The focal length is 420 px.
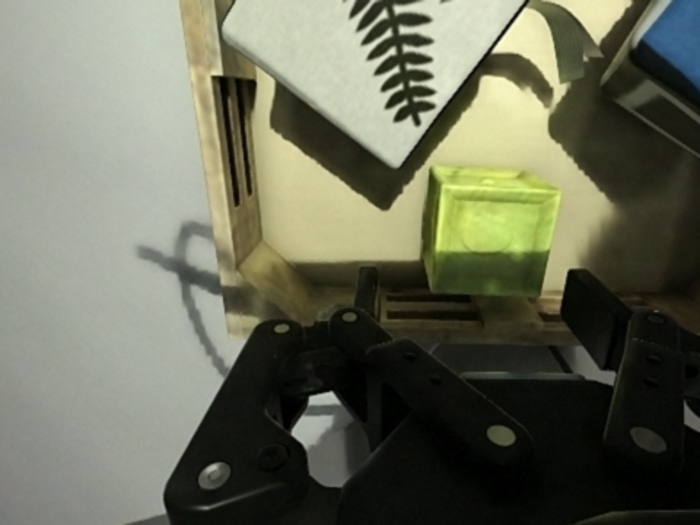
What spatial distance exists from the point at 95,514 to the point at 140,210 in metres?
0.277

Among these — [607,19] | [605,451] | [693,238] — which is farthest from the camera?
[693,238]

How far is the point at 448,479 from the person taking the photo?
72 millimetres

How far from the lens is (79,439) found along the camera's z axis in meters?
0.332

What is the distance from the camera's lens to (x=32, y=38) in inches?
8.93

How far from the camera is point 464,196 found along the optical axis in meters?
0.181

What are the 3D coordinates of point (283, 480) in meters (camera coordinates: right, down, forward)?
(-0.011, 0.037, 0.071)

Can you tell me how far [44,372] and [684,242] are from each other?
1.406 feet

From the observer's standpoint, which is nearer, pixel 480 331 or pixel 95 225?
pixel 480 331

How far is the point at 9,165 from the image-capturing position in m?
0.254

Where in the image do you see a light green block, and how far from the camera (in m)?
(515, 232), 0.188 m

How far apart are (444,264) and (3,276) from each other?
0.280 meters

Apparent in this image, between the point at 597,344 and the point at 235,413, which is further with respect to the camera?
the point at 597,344

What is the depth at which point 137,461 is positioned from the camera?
1.104ft

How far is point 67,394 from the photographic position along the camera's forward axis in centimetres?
31.6

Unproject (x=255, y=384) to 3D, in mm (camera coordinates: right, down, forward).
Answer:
(-21, 27, 94)

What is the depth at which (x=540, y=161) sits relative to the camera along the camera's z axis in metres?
0.221
